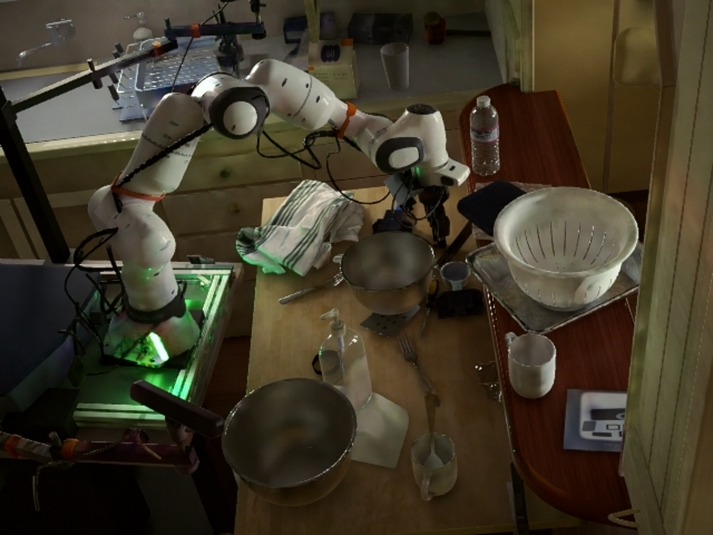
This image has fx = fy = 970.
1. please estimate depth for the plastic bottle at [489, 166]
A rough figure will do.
about 2.2 meters
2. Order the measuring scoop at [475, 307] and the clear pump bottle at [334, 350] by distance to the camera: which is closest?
the clear pump bottle
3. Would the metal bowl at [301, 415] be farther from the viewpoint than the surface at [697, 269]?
yep
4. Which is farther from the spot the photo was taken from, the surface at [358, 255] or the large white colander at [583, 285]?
the surface at [358, 255]
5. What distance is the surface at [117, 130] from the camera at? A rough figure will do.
about 2.9 meters
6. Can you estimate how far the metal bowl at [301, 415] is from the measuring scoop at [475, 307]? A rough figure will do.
about 0.5 meters
